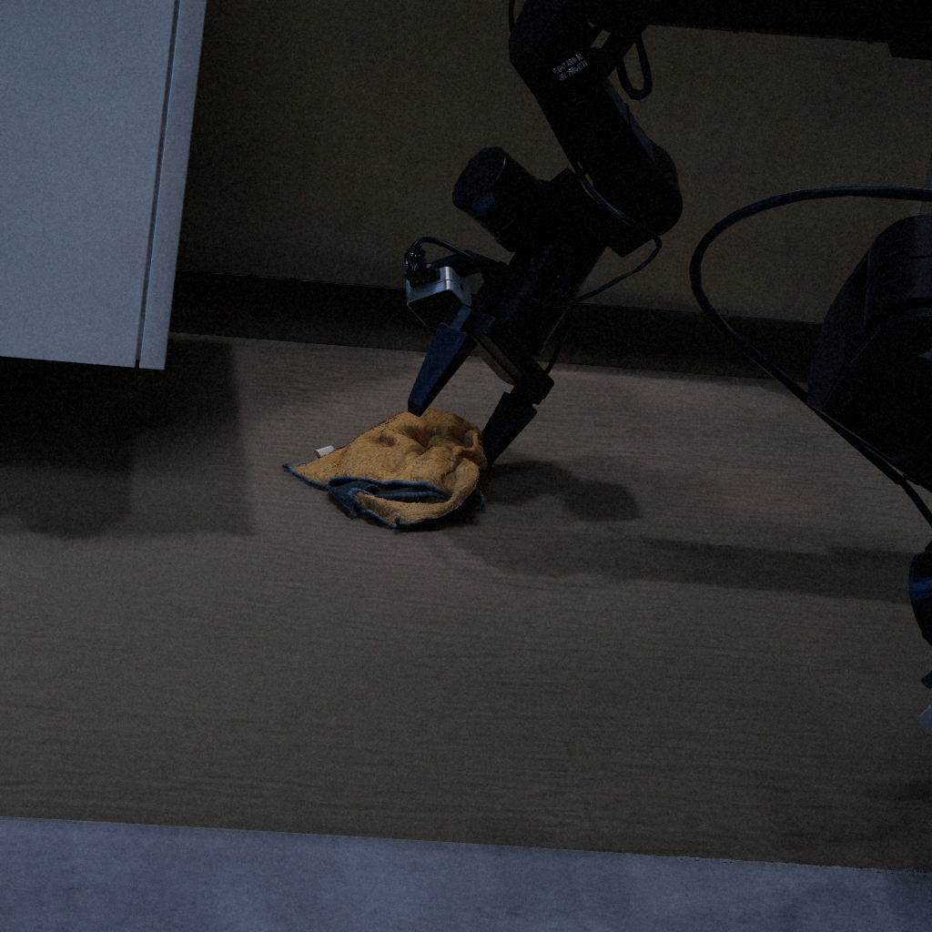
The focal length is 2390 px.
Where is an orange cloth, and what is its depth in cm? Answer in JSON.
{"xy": [407, 470], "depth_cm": 178.8}
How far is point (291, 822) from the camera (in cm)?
133.6
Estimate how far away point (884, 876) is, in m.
1.351
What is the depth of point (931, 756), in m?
1.520
